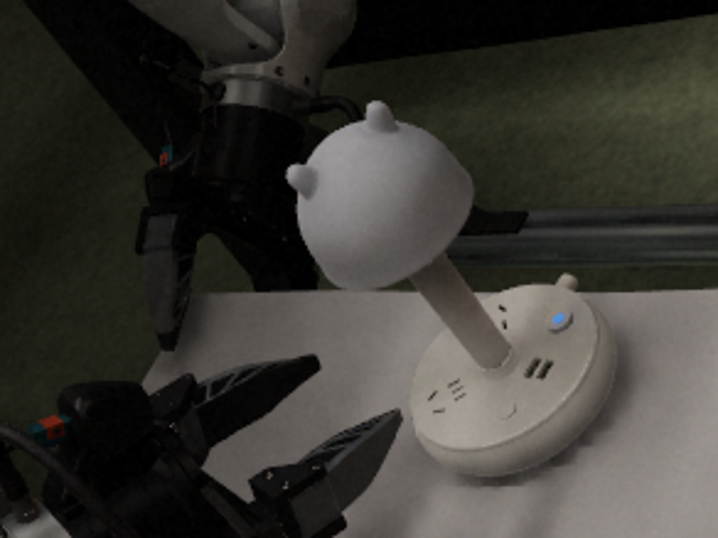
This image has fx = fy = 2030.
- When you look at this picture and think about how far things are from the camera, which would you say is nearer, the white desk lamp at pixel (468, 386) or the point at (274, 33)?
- the white desk lamp at pixel (468, 386)
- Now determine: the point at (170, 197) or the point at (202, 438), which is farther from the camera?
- the point at (170, 197)
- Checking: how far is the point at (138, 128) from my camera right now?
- 224.9cm
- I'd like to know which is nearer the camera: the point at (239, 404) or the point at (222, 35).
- the point at (239, 404)
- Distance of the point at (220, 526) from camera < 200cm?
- yes
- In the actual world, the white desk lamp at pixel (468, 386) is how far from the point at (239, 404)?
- 12.5cm
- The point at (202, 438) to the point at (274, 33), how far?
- 38.8cm
